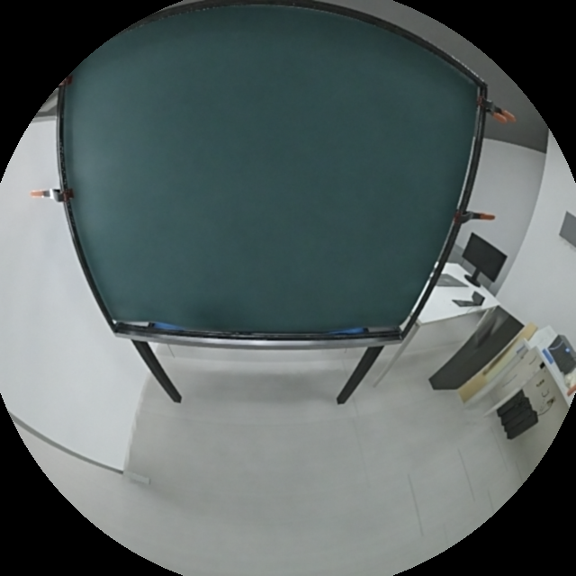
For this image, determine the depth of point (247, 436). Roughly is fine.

Estimated at 102 centimetres.

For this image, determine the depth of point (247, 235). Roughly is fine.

Estimated at 50 centimetres.

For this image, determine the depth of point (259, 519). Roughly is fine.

Estimated at 60 centimetres.

